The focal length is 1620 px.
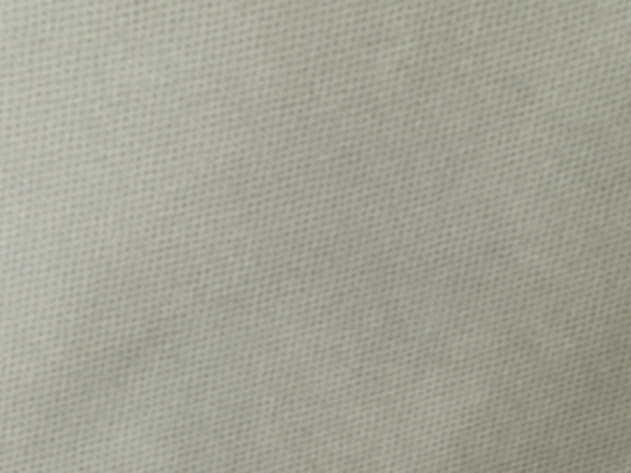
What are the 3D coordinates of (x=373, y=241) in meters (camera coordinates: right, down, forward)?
(0.012, 0.001, 0.344)

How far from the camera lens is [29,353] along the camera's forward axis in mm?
337

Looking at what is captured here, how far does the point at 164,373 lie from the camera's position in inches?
13.51

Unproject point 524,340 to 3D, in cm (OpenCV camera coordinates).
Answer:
(4.6, 2.3, 35.8)

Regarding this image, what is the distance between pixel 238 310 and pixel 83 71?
0.197ft

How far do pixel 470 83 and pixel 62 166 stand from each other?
86 mm

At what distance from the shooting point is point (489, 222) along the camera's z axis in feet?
1.141

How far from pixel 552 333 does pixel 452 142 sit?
0.050 metres

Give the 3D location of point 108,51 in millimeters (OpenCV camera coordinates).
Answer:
(-41, -37, 324)

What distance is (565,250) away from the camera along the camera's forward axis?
35.3 cm

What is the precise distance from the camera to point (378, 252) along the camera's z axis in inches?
13.58

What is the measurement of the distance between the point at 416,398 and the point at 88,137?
0.303ft

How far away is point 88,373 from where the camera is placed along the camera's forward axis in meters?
0.340

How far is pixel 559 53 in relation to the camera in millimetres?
339

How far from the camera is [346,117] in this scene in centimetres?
33.5

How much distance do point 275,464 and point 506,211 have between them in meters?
0.074

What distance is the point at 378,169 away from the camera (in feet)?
1.115
